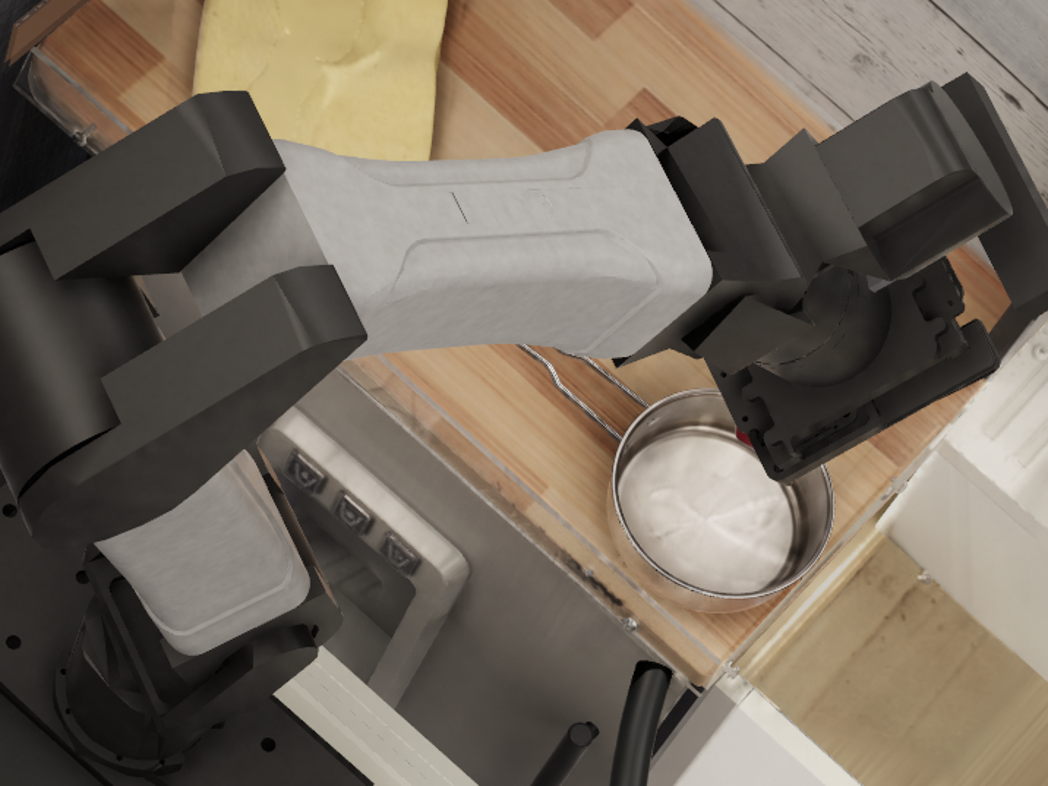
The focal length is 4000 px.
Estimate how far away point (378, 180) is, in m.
1.252
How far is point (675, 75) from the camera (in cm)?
180.8
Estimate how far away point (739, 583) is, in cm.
170.5
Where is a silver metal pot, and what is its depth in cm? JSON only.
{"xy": [712, 505], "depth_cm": 171.7}
